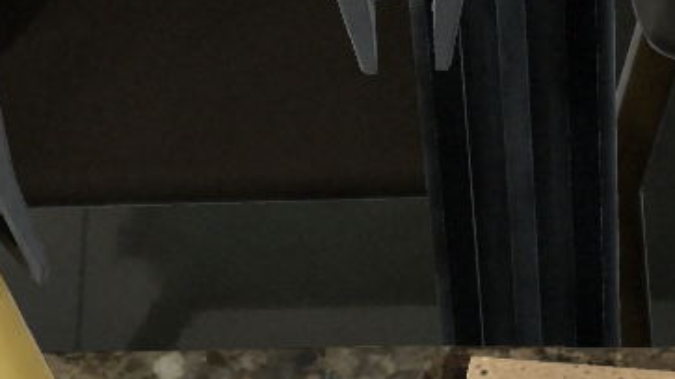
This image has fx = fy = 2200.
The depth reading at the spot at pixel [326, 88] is 6 feet.
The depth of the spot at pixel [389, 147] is 5 feet.
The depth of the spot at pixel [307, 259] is 7 feet.
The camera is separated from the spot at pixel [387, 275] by 7 feet.
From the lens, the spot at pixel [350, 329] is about 7 feet away.
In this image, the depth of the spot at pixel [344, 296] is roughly 7 feet.
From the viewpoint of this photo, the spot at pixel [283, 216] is 7 feet away.
